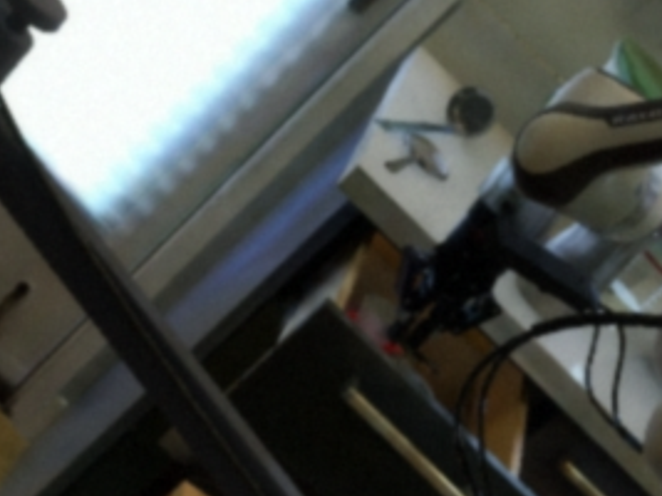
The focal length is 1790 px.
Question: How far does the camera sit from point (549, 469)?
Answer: 208 cm

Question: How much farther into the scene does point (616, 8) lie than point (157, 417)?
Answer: 39 cm

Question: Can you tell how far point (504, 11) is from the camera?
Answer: 256 cm

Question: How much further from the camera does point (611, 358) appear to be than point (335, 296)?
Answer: 31 cm

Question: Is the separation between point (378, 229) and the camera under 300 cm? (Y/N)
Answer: Y

